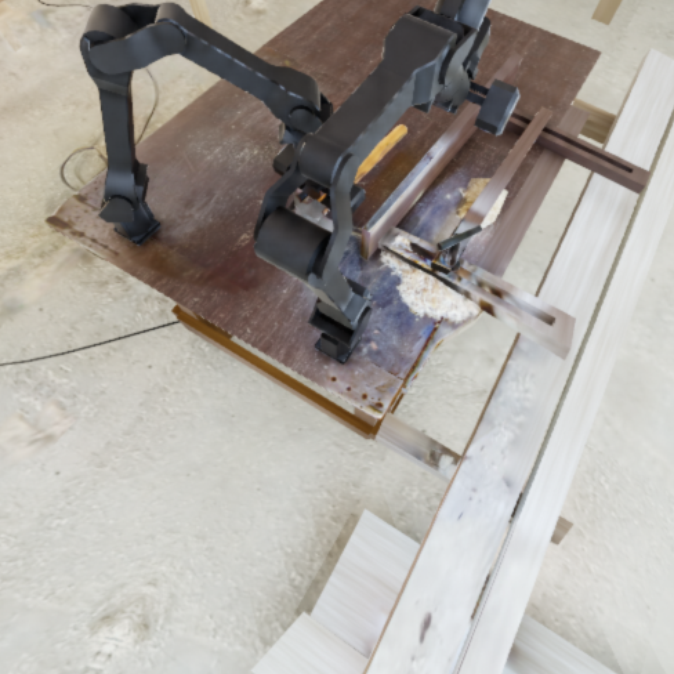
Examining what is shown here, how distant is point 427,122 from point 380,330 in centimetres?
61.9

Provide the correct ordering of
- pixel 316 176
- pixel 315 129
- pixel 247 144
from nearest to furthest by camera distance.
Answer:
pixel 316 176 → pixel 315 129 → pixel 247 144

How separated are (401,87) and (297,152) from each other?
126 mm

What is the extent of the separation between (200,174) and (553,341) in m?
0.83

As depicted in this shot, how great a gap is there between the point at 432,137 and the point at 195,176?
1.887 ft

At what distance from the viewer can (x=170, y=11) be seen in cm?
54.3

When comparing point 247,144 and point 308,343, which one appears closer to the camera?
point 308,343

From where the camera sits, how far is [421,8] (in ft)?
1.52

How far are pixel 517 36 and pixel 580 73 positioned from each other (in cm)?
23.2

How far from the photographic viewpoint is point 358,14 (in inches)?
50.10

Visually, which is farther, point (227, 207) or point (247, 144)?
point (247, 144)

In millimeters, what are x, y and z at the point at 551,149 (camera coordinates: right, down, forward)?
(540, -472, 1013)

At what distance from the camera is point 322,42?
1205 millimetres

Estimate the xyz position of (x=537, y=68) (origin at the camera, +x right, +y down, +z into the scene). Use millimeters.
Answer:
(582, -779, 1171)

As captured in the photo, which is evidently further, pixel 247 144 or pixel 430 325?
pixel 247 144

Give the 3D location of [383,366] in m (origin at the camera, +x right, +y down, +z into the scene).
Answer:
(0.085, 0.054, 0.760)

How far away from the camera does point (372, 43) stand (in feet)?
3.96

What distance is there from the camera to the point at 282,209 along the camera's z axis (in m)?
0.42

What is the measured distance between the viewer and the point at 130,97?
2.129 feet

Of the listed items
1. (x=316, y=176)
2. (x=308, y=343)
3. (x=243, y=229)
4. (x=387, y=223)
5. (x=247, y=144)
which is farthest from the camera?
(x=247, y=144)

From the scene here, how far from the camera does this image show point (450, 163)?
0.99 meters

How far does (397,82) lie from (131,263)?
2.144 feet

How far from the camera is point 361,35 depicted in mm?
1225
